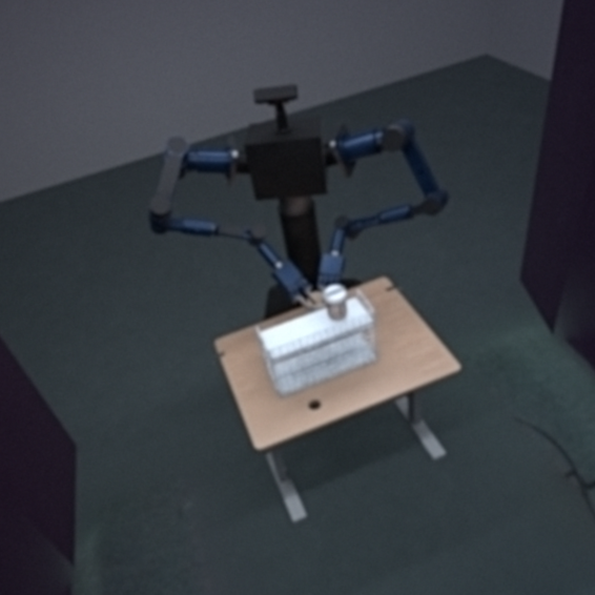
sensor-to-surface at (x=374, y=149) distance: 2.03 m
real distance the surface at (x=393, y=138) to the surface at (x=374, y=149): 0.10 m
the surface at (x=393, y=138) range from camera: 1.95 m
